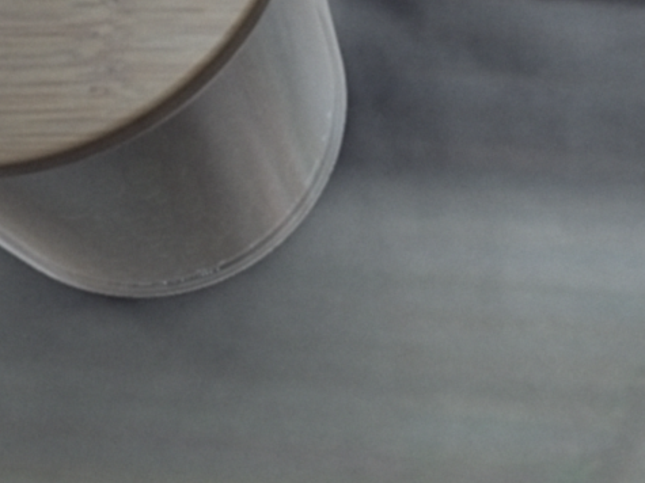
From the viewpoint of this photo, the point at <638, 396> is 211 mm away.
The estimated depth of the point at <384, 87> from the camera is 227 mm.
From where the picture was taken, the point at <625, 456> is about 209 mm away.
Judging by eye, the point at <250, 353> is 219 mm from the camera.
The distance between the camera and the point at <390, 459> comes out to 213 mm.
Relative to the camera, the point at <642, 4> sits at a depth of 226 mm.
